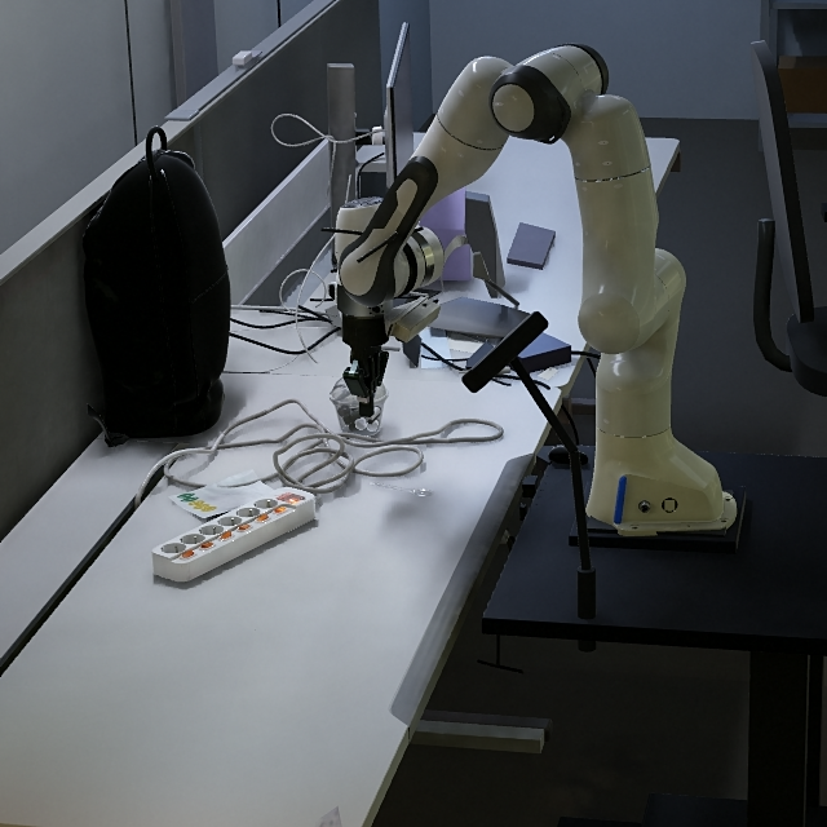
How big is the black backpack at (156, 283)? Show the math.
Real size ≈ 53.0 cm
Endpoints: (152, 128), (161, 438)
Apparent size = √((161 - 152)² + (438 - 128)²) = 310 px
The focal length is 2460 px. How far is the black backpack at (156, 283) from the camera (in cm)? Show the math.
Depth = focal length · real size / apparent size = 2460 · 53.0 / 310 = 420.6 cm
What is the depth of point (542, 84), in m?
3.436
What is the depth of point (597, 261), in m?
3.500
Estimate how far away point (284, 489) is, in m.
3.898
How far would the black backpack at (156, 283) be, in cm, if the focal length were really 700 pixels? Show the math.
Depth = focal length · real size / apparent size = 700 · 53.0 / 310 = 119.7 cm
